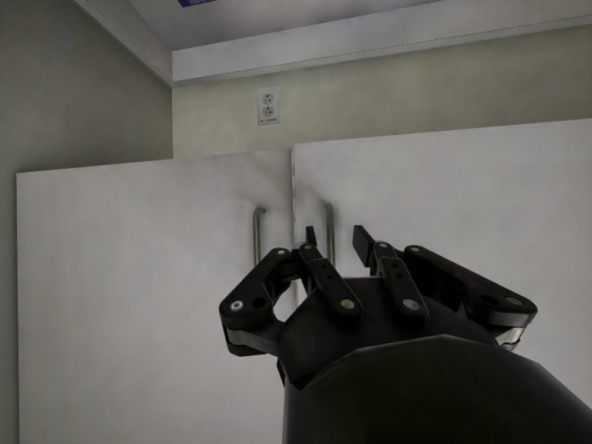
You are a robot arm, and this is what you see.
Input: Along the viewing direction, how far away is pixel (31, 230)? A rough figure will do. Answer in a sentence.
Output: From where the picture was taken, pixel (31, 230) is about 28 cm away.
Input: What is the direct line distance between pixel (225, 140) and pixel (314, 23)? A rough figure will do. Tell me briefly.
Output: Between pixel (225, 140) and pixel (314, 23), the distance is 42 cm.
Input: I want to know how far pixel (277, 438) is from pixel (31, 230). A rough figure will do. Answer in a sentence.
Output: The vector from pixel (277, 438) to pixel (31, 230) has a length of 47 cm.
Input: What is the distance between pixel (176, 175) and pixel (378, 222), measured point to point? A rough figure will do. Tell me briefly.
Output: The distance of pixel (176, 175) from pixel (378, 222) is about 26 cm.
Input: distance from camera to pixel (378, 222)? A rough figure will do. Answer in a sentence.
Output: The distance between the camera and pixel (378, 222) comes out to 20 cm.
Input: Where along the depth axis is pixel (176, 175), counting from the camera? A rough figure will do. Tell me briefly.
Output: From the lens, pixel (176, 175) is about 25 cm away.
